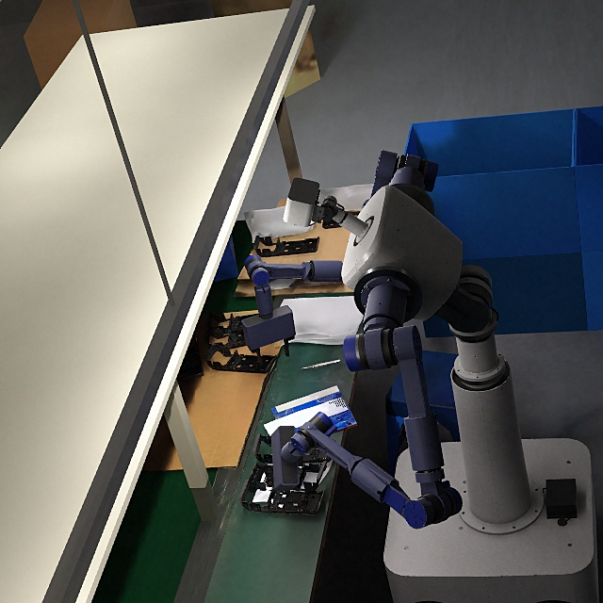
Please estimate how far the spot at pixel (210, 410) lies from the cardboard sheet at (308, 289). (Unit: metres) About 0.62 m
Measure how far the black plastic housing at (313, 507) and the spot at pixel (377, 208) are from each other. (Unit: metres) About 0.80 m
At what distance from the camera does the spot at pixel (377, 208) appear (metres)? About 3.12 m
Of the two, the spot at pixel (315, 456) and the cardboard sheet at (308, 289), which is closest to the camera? The spot at pixel (315, 456)
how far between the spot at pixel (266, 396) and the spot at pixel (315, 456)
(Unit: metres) About 0.35 m
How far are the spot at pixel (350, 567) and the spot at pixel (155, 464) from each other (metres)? About 0.80 m
